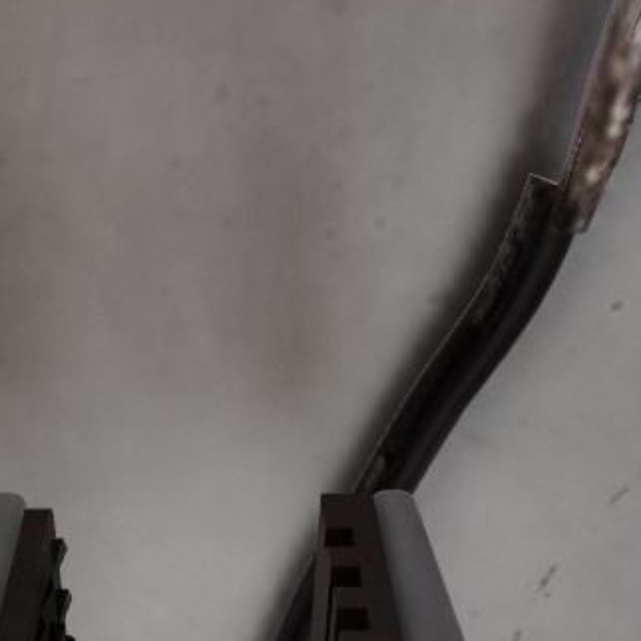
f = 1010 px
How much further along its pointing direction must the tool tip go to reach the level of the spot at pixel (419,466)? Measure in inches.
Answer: 0.7in
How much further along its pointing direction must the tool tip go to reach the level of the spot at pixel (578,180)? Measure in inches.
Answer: 0.6in
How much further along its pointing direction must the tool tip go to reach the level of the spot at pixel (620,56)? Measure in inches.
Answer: 0.6in
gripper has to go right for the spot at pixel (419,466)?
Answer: Yes
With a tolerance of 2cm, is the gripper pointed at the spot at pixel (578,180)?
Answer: No
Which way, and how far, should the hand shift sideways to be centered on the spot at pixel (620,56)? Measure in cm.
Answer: Right by 3.1cm
